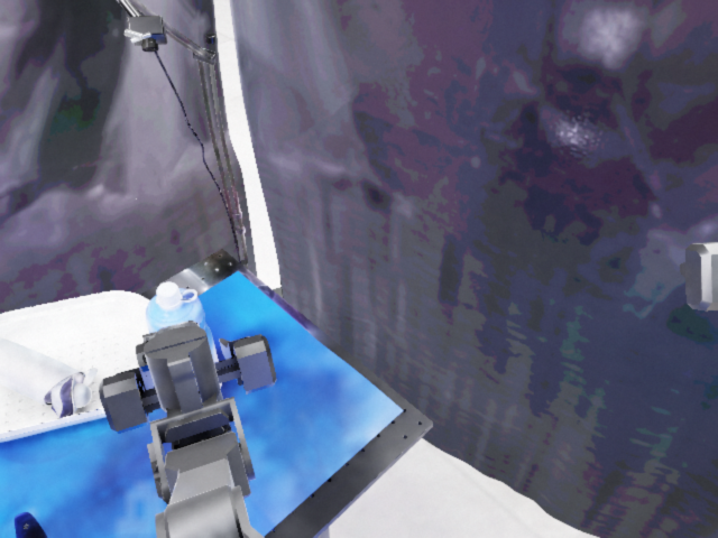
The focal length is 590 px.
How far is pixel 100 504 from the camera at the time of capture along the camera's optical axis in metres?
0.721

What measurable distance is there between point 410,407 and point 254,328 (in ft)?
0.908

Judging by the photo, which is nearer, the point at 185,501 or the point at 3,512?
the point at 185,501

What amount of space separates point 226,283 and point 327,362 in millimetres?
244

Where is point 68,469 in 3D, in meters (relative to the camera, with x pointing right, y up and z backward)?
(-0.373, -0.258, -0.754)

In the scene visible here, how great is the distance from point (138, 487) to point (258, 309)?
322 millimetres

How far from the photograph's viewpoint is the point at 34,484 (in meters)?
0.739

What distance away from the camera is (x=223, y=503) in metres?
0.330

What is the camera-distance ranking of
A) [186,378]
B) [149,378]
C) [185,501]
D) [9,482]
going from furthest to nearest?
[9,482], [149,378], [186,378], [185,501]

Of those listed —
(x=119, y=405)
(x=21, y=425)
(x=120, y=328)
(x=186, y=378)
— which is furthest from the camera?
(x=120, y=328)

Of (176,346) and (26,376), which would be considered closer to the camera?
(176,346)

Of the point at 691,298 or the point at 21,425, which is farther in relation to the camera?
the point at 21,425

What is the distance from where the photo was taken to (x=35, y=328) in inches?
35.28

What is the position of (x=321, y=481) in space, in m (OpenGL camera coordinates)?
(-0.048, -0.271, -0.747)

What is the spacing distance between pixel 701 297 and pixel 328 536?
796 mm

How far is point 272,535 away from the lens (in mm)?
699

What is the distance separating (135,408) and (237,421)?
0.172 meters

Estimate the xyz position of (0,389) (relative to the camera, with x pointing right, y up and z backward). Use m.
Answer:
(-0.513, -0.172, -0.838)

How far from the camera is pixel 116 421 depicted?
2.073 feet

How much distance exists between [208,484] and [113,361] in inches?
22.30

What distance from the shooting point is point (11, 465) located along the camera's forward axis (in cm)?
75.7

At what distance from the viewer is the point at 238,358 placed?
0.659 metres

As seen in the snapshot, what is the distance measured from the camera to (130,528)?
0.701m
